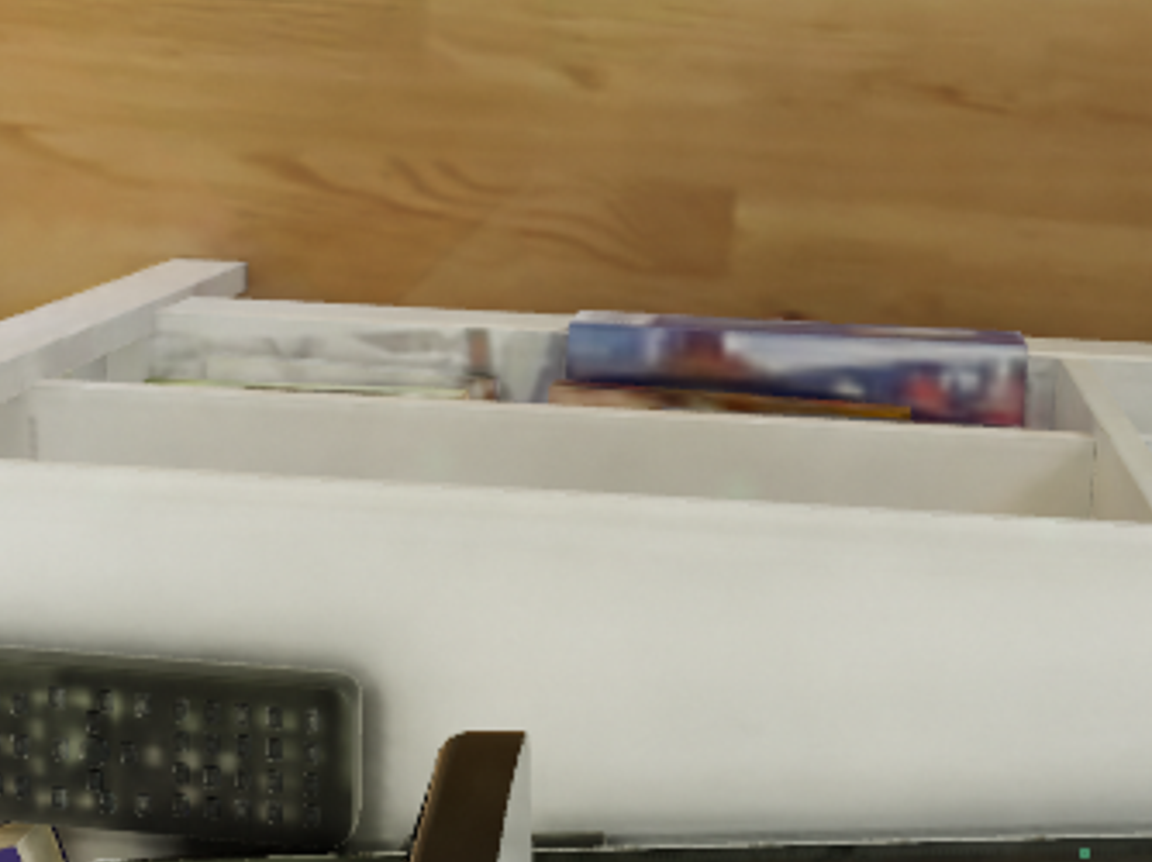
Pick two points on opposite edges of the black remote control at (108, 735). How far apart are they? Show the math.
True size ≈ 5.7 cm
Endpoints: (101, 830), (114, 655)
Apparent size = √((114 - 101)² + (830 - 655)²) = 175 px
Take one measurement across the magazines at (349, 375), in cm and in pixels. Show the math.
True size ≈ 17.5 cm
Endpoints: (207, 364), (499, 388)
Apparent size = √((499 - 207)² + (388 - 364)²) = 293 px
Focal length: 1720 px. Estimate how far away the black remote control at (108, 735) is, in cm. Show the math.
Distance from the camera = focal length × true size / apparent size = 1720 × 5.7 / 175 = 56.0 cm
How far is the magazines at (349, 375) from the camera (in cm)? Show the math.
Distance from the camera = focal length × true size / apparent size = 1720 × 17.5 / 293 = 102.7 cm
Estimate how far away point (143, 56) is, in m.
1.16
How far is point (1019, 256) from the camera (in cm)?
113.8
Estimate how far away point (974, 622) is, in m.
0.54
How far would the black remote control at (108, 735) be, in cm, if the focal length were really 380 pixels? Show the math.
Distance from the camera = focal length × true size / apparent size = 380 × 5.7 / 175 = 12.4 cm
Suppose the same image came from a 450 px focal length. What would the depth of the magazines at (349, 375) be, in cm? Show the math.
Distance from the camera = focal length × true size / apparent size = 450 × 17.5 / 293 = 26.9 cm
